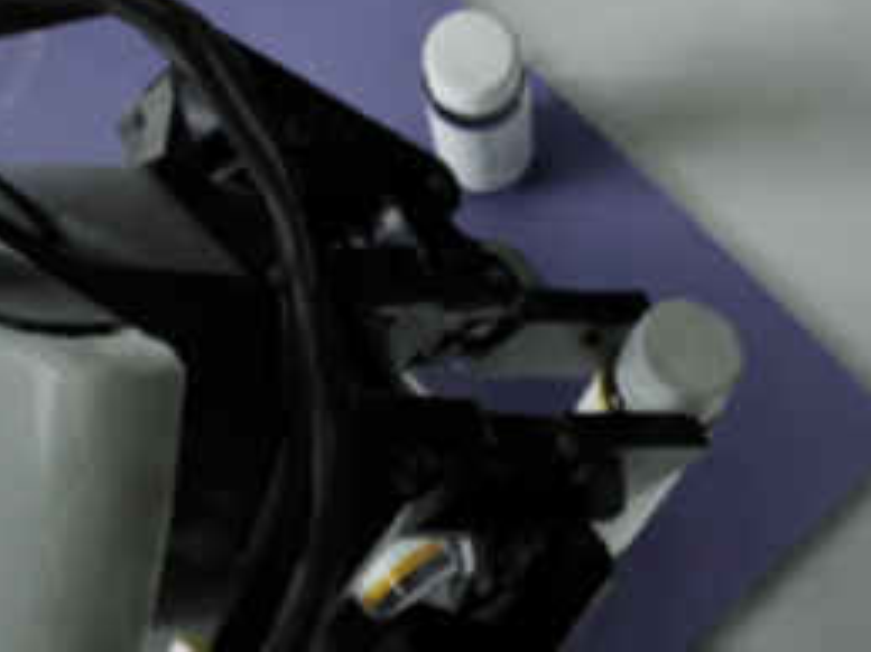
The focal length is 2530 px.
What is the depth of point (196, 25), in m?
0.32
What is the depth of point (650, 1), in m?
0.65
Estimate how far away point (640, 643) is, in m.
0.59
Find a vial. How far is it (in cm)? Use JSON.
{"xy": [479, 169], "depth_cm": 60.8}
